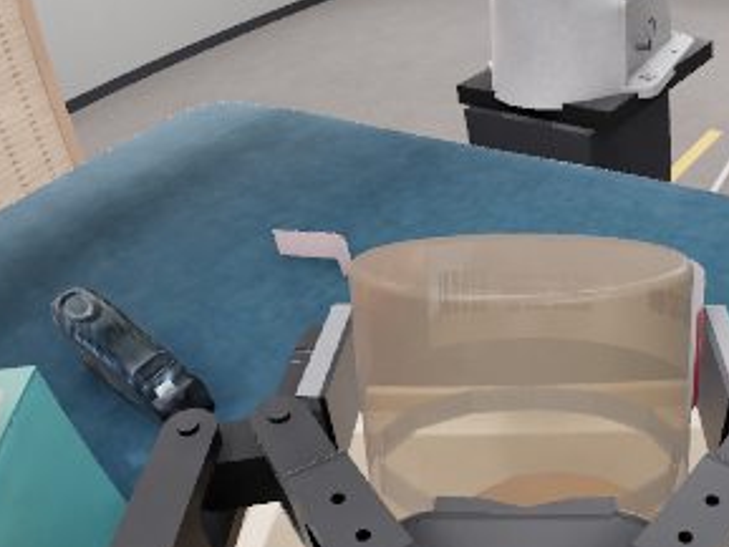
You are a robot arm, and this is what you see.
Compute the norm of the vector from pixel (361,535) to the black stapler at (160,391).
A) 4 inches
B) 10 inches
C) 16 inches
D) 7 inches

B

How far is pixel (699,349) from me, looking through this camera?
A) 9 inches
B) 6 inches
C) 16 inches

B

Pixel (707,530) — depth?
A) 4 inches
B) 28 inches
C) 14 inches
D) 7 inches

A

